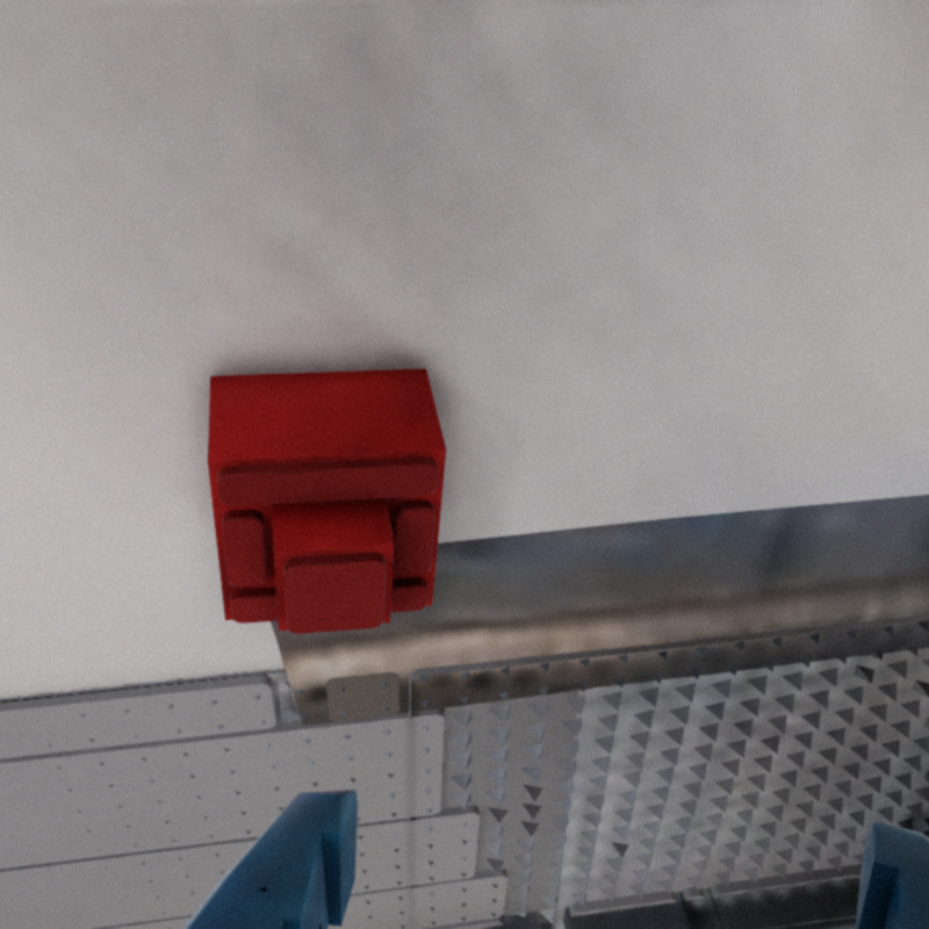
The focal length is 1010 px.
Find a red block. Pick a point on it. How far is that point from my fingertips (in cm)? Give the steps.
Where the fingertips would meet: pixel (499, 787), depth ≈ 9.6 cm
Red block: pixel (299, 484), depth ≈ 13.6 cm
Ahead = object depth - fingertip depth = 13.6 - 9.6 = 4.0 cm
Right of the fingertips ≈ -2.4 cm
Down from the fingertips ≈ -2.8 cm
Straight-line distance = √(ahead² + right² + down²) = √(4.0² + (-2.4)² + (-2.8)²) = 5.4 cm
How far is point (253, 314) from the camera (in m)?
0.14
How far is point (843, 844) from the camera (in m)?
0.28
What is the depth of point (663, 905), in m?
0.28
